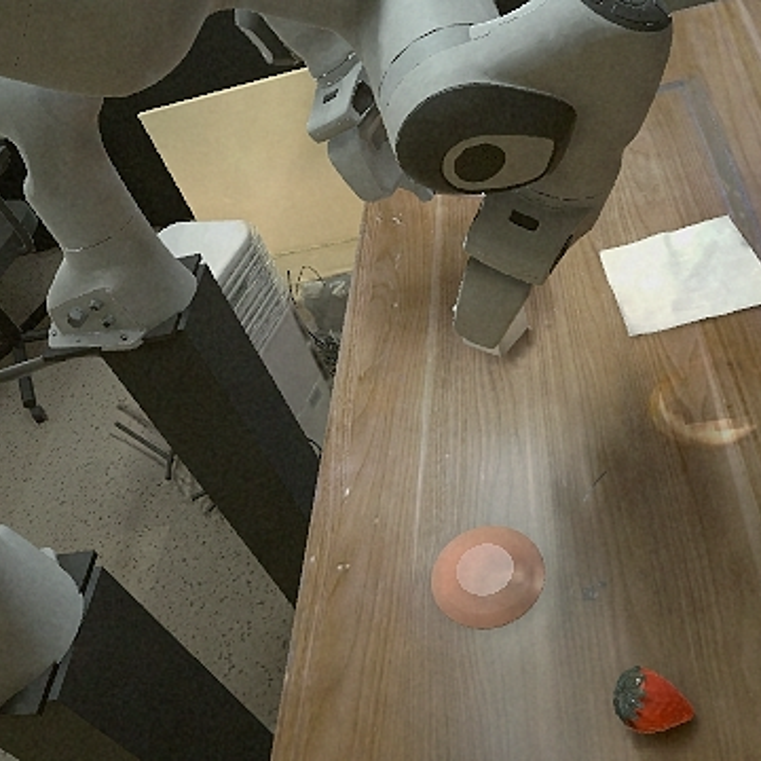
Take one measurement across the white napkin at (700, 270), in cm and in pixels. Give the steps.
True size ~ 15.1 cm
Endpoints: (615, 295), (756, 255)
Size in the image = sqrt((756 - 615)**2 + (295 - 255)**2) = 147 px
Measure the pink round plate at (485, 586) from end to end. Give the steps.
True size ~ 9.8 cm
Endpoints: (431, 578), (545, 578)
Size in the image = 545 - 431 = 114 px
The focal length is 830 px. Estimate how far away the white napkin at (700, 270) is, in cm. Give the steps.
Depth = focal length * true size / size in the image = 830 * 15.1 / 147 = 85.3 cm
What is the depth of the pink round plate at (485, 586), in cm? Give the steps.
Depth = focal length * true size / size in the image = 830 * 9.8 / 114 = 71.4 cm
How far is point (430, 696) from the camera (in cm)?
65.6
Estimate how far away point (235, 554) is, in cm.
194.7
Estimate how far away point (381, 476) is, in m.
0.825
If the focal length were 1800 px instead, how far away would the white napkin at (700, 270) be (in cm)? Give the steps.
Depth = focal length * true size / size in the image = 1800 * 15.1 / 147 = 184.9 cm
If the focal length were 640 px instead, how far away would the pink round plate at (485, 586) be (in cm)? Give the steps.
Depth = focal length * true size / size in the image = 640 * 9.8 / 114 = 55.0 cm
